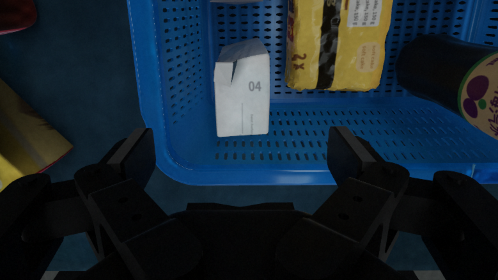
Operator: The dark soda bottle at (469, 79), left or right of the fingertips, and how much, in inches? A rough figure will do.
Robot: 6 in to the right
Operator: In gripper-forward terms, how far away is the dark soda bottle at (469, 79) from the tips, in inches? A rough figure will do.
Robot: About 3 in
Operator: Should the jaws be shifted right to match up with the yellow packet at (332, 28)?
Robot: Yep
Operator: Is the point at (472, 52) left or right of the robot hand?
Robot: Right
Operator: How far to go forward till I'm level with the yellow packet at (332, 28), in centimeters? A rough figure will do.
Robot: About 13 cm
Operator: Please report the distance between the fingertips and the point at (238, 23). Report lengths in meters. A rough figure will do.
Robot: About 0.19 m
